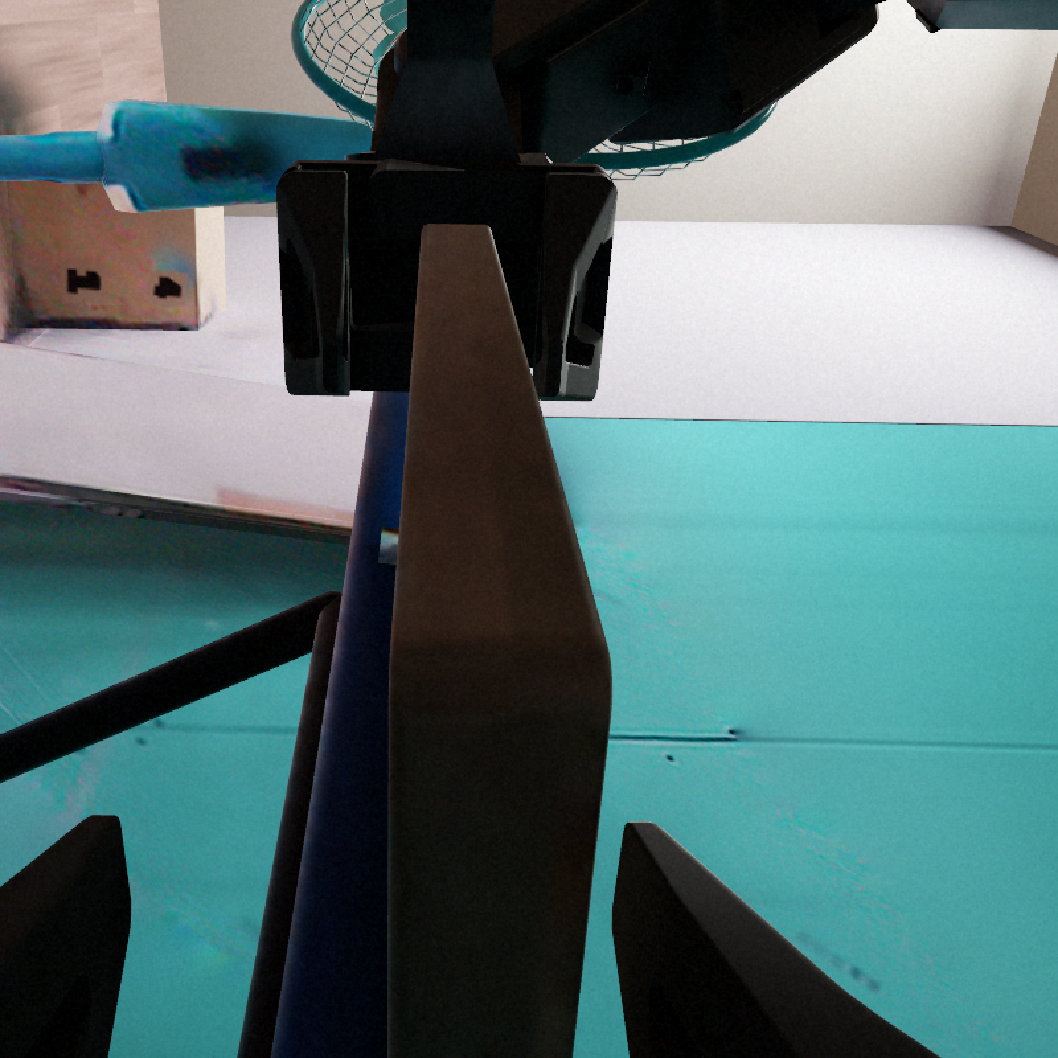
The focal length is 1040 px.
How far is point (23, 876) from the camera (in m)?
0.088
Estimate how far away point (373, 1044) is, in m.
0.151
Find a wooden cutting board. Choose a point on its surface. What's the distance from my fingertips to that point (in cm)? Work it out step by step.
Where the fingertips would meet: at (372, 865), depth ≈ 10.6 cm
Wooden cutting board: at (513, 648), depth ≈ 7.8 cm
Forward = object depth − fingertip depth = 7.8 − 10.6 = -2.8 cm
Right of the fingertips ≈ 1.1 cm
Down from the fingertips ≈ -2.5 cm
Straight-line distance = √(forward² + right² + down²) = √((-2.8)² + 1.1² + (-2.5)²) = 3.9 cm
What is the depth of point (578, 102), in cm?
45.4
